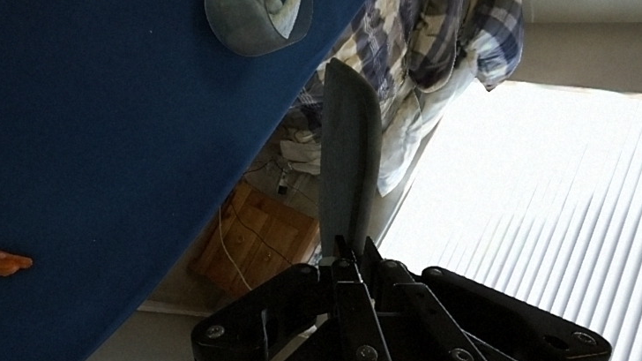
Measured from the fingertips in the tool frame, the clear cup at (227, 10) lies 111mm left, 189mm up and 157mm forward.
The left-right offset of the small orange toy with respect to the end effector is 296mm left.
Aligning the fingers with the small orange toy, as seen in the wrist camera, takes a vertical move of 36mm down.
